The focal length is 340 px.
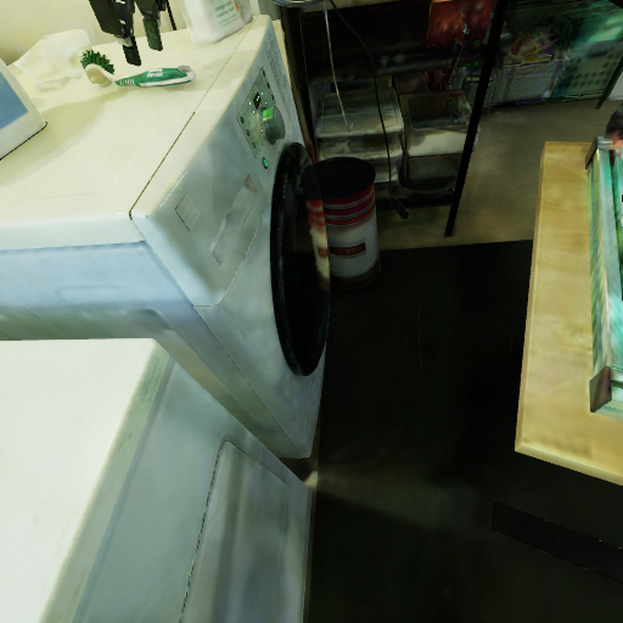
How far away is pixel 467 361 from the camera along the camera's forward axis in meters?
1.226

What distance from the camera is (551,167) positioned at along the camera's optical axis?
0.626 metres

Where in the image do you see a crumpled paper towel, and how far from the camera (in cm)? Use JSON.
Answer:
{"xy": [43, 63], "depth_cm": 68.5}

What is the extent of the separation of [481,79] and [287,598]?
1561 mm

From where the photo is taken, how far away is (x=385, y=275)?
1534 millimetres

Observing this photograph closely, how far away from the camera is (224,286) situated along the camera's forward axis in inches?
17.75

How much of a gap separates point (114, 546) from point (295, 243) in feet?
1.606

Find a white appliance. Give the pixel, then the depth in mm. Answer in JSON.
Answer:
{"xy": [248, 520], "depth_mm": 547}

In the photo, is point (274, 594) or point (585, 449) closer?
point (585, 449)

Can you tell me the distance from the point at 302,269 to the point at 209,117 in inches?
12.16

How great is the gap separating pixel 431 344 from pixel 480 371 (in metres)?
0.189

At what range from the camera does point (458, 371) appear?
1210 mm

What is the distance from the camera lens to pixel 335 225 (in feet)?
4.102

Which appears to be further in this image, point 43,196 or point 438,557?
point 438,557

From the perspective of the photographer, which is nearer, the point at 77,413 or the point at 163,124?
the point at 77,413

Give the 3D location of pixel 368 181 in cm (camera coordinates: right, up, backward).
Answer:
(19.6, 44.9, -116.7)

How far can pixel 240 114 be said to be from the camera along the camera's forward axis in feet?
1.621

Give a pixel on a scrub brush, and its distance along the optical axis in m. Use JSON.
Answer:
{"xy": [105, 69], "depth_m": 0.595}

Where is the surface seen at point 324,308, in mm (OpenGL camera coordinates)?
(35, 8, -925)

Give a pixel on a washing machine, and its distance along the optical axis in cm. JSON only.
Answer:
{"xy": [302, 211], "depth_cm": 67.8}

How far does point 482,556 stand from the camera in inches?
35.30
